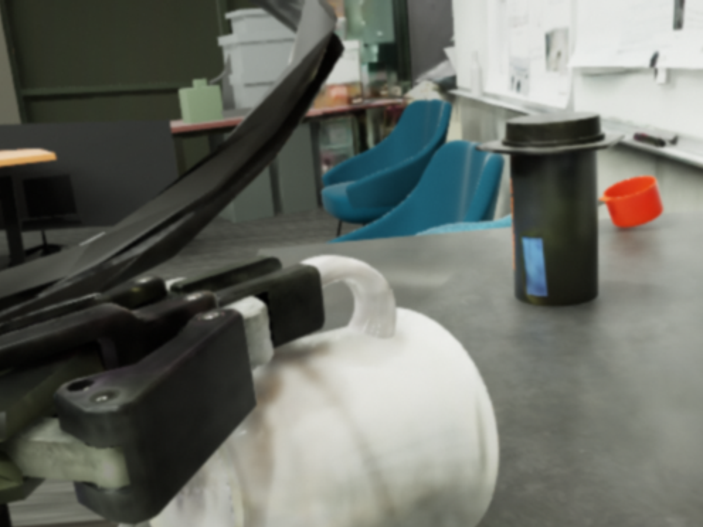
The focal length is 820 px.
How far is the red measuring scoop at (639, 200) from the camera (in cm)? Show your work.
Real span ~ 5.1 cm
Opposite edges: (608, 208), (660, 195)
Span in pixels = sqrt((660 - 608)**2 + (208 - 195)**2) = 54 px
Depth = focal length * real span / span in pixels = 820 * 5.1 / 54 = 77.4 cm
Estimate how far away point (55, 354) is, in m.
0.20
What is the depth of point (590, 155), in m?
0.58
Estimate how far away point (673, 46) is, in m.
1.54
